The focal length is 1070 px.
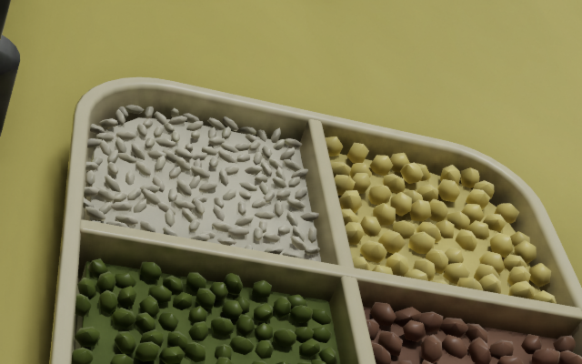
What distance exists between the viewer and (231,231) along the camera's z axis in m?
0.306

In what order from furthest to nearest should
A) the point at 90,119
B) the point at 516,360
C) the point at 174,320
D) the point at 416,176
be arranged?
the point at 416,176
the point at 90,119
the point at 516,360
the point at 174,320

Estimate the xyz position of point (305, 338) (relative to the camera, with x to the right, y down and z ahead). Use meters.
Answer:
(0.004, 0.041, 0.282)

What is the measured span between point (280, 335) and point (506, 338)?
0.074 meters

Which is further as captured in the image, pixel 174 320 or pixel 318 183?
pixel 318 183

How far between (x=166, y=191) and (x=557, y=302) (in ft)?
0.409

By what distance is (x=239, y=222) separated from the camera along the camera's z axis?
0.312 metres

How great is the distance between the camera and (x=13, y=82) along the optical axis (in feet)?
0.944

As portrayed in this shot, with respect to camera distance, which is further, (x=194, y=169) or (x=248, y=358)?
(x=194, y=169)

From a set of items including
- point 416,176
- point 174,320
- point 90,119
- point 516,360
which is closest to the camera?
point 174,320

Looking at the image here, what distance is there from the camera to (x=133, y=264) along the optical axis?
28.4cm

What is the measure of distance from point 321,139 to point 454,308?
0.243 ft

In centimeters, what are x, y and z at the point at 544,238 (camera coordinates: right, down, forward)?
(8.2, 1.8, 34.6)

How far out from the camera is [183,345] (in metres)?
0.264

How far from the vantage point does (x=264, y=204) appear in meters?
0.323

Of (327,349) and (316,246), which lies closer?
(327,349)

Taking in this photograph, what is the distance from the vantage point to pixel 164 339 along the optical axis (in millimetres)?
267

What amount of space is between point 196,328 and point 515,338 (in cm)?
9.9

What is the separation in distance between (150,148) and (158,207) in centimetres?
2.8

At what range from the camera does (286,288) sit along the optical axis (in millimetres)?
295

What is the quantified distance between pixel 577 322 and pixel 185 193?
0.122 meters

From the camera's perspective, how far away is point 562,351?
30.7 cm

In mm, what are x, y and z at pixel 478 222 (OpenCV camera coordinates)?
(61, 13, 348)
